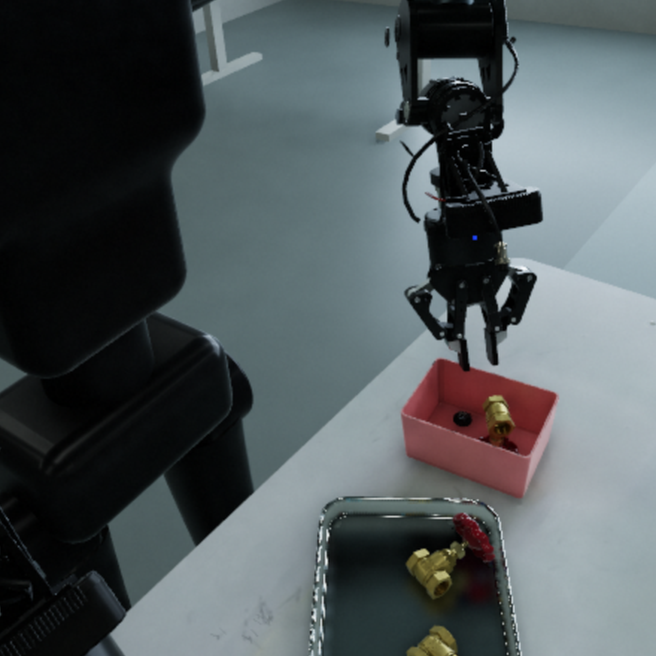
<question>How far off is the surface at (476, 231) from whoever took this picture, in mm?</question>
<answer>The surface at (476, 231) sits about 699 millimeters away.</answer>
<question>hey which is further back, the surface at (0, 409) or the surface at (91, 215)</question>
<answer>Farther: the surface at (0, 409)</answer>
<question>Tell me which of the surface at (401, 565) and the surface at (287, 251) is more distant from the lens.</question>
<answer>The surface at (287, 251) is further away.</answer>
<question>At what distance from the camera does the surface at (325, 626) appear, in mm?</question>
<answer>Roughly 715 millimeters.</answer>
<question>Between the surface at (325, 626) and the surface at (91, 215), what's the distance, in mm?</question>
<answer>approx 420 millimeters</answer>
